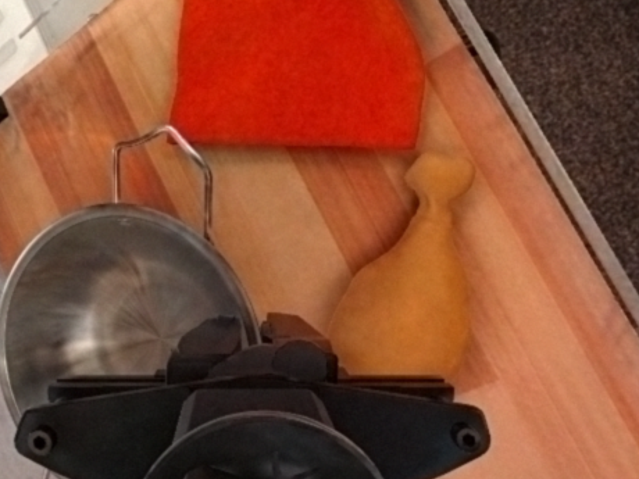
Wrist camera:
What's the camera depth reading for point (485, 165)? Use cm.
~22.6 cm
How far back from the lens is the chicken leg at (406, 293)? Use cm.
~21.0 cm
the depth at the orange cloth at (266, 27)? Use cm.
~23.7 cm
